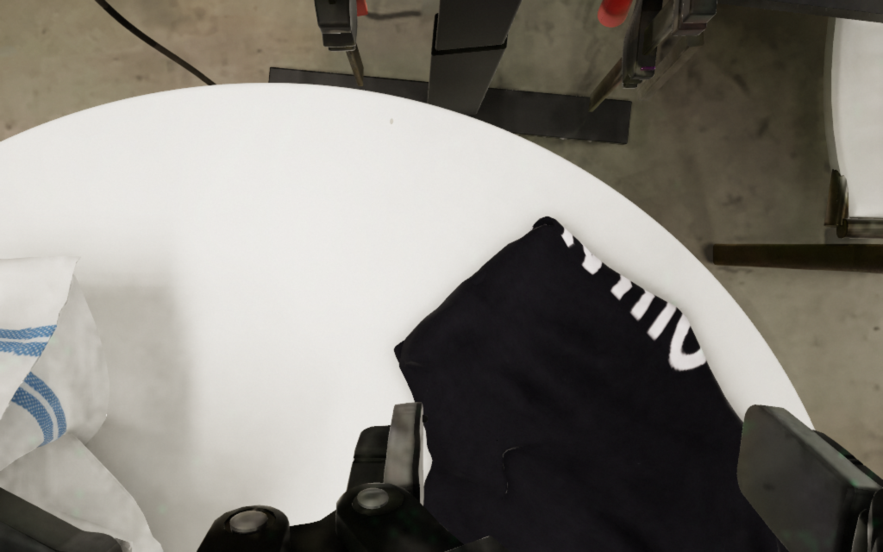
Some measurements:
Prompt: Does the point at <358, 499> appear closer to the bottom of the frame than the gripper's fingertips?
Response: Yes.

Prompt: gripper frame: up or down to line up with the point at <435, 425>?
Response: For pointing at the point at <435, 425>, the required vertical shift in the gripper's own frame is down.

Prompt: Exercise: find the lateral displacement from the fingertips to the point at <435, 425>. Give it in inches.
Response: That's 1.2 inches left.

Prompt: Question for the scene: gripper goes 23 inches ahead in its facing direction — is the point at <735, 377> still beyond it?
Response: No.

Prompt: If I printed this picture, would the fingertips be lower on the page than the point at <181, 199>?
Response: Yes.

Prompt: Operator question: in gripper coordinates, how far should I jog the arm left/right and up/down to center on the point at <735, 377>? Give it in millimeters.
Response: The gripper should go 197 millimeters right and 126 millimeters down.

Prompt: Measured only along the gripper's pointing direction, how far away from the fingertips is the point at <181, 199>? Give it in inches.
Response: Approx. 14.1 inches.

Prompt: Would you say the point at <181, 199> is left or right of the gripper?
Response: Going by the photo, left.

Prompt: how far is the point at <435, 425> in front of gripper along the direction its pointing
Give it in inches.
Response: 12.4 inches.

